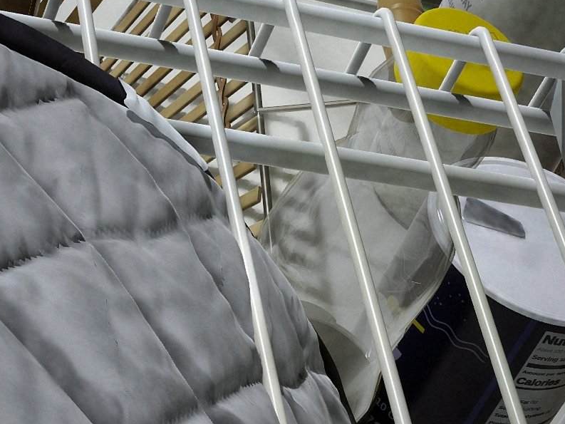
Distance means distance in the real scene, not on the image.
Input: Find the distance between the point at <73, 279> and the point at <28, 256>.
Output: I'd say 0.8 centimeters.
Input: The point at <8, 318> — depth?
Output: About 29.1 centimeters from the camera.
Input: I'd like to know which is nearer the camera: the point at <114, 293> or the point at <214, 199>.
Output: Going with the point at <114, 293>.
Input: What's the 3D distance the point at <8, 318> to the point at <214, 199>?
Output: Roughly 8.4 centimeters in a straight line.
